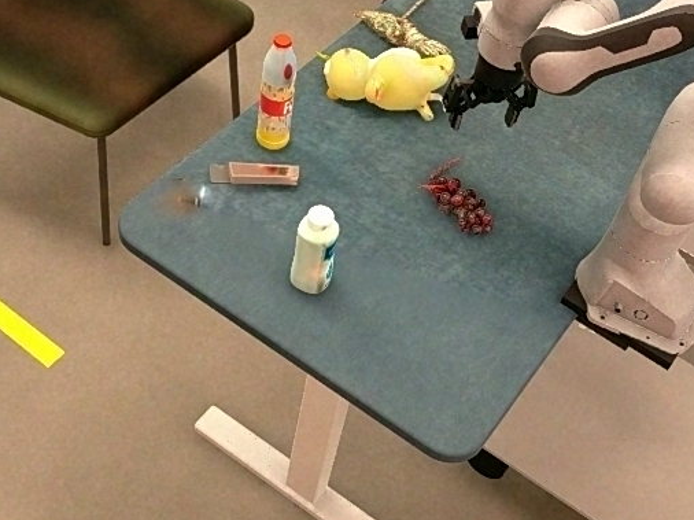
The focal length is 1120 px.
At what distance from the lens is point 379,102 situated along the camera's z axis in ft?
6.626

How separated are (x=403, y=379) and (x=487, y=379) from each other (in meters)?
0.132

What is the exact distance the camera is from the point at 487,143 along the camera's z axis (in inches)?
80.41

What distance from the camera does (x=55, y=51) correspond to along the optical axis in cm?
258.9

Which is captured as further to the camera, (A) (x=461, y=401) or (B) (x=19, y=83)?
(B) (x=19, y=83)

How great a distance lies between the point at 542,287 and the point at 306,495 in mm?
858

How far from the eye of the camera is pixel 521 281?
1859 mm

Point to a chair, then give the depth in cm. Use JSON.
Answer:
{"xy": [128, 44], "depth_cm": 263.5}

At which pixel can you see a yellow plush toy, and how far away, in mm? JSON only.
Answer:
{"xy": [401, 72], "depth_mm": 1983}

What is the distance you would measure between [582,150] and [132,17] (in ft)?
3.924

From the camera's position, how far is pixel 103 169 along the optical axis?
264.2cm

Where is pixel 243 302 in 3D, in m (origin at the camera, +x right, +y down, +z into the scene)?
(-0.162, 0.066, 1.760)

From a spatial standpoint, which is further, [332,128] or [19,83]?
[19,83]

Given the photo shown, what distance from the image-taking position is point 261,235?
6.053 ft

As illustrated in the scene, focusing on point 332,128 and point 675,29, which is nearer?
point 675,29

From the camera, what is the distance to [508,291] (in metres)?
1.843

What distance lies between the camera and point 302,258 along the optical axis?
1730mm

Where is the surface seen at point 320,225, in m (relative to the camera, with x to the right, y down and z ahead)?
(-0.040, -0.051, 1.671)

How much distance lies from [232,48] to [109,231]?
551 mm
